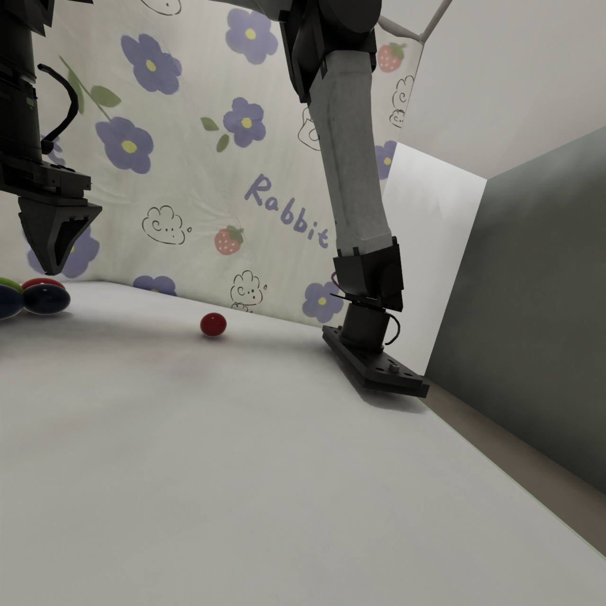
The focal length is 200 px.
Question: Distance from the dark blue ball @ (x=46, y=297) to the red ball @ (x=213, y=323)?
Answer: Approx. 171 mm.

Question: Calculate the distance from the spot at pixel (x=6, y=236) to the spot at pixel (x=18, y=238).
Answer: Approx. 12 mm.

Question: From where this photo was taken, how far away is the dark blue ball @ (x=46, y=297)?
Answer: Approx. 214 mm.

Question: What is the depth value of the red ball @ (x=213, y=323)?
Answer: Approx. 271 mm.

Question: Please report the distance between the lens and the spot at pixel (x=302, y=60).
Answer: Approx. 216 mm.

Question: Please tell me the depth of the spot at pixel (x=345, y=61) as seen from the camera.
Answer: Approx. 190 mm.

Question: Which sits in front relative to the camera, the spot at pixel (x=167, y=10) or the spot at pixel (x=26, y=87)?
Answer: The spot at pixel (x=26, y=87).

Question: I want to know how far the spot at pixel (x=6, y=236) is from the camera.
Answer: Approx. 290 mm.

